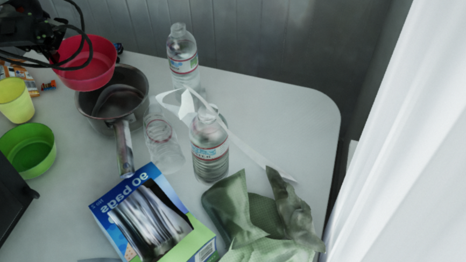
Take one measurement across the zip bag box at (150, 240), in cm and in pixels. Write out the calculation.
Actual size ≈ 12.7 cm
Edge pixels: (123, 261), (190, 211)
Apparent size = √((190 - 123)² + (261 - 211)²) = 84 px
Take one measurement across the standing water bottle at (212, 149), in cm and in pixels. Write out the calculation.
Actual size ≈ 6.4 cm
Edge pixels: (191, 152), (228, 147)
Apparent size = √((228 - 191)² + (152 - 147)²) = 37 px
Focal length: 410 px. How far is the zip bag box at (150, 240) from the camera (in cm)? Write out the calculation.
Distance from the camera = focal length × actual size / apparent size = 410 × 12.7 / 84 = 62.0 cm
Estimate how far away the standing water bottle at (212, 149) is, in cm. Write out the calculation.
Distance from the camera = focal length × actual size / apparent size = 410 × 6.4 / 37 = 70.9 cm
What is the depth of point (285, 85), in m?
0.924
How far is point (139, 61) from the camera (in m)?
1.005
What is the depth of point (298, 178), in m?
0.768
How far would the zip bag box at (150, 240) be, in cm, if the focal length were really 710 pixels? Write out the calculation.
Distance from the camera = focal length × actual size / apparent size = 710 × 12.7 / 84 = 107.3 cm
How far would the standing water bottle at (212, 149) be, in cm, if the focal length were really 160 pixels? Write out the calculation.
Distance from the camera = focal length × actual size / apparent size = 160 × 6.4 / 37 = 27.7 cm
